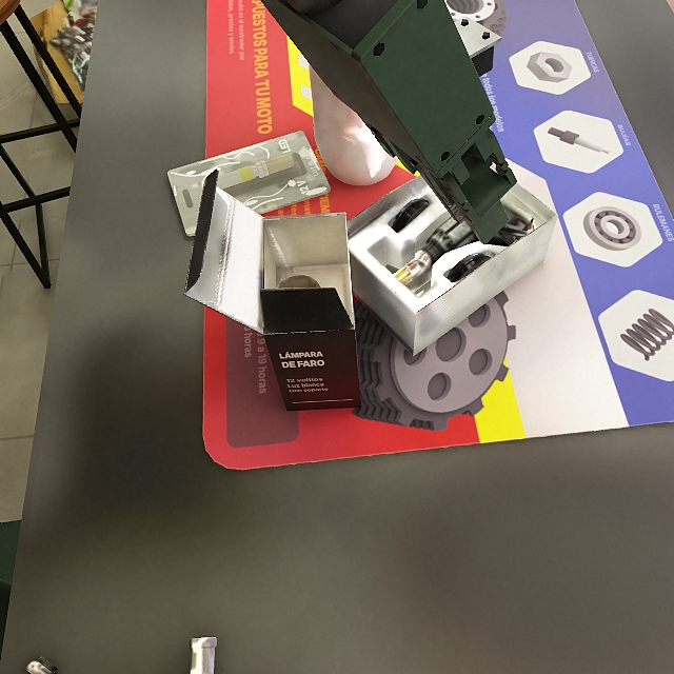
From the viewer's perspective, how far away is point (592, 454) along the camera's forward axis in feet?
1.562

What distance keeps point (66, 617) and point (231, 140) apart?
1.409 ft

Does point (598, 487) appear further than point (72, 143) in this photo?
No

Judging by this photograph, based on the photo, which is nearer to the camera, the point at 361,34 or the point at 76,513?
the point at 361,34

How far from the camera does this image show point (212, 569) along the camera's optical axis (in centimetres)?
45.3

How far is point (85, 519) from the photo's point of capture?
0.476m

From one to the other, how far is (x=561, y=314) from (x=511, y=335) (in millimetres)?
44

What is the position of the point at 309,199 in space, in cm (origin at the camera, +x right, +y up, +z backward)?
(-2.5, 12.1, -61.1)

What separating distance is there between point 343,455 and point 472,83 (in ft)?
0.890

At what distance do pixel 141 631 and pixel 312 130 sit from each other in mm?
452

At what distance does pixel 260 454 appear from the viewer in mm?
490

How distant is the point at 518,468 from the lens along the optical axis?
475 millimetres

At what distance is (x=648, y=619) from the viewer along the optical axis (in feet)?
1.379

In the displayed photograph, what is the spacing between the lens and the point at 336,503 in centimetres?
47.0

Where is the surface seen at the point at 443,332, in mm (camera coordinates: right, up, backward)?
(82, 4, -528)

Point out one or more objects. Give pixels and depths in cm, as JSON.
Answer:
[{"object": "black ring", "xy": [414, 211], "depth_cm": 53.1}, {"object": "small black carton", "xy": [311, 334], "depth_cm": 41.4}]

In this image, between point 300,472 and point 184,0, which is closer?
point 300,472

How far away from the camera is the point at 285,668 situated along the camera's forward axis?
0.420 metres
